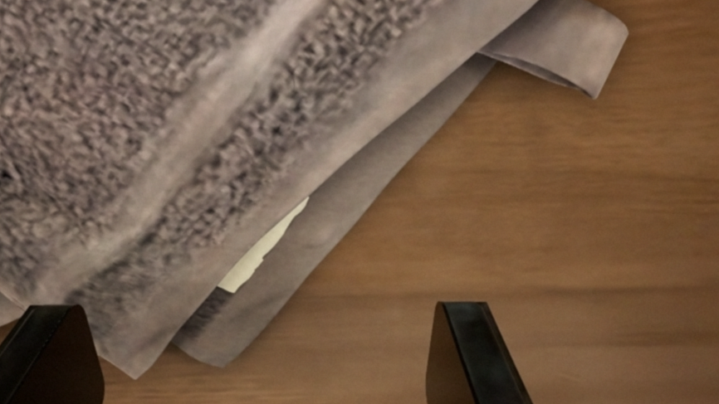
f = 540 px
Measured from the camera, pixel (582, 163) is 0.15 m away.
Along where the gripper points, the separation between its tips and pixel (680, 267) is 0.07 m.
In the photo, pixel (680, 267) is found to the right of the gripper.
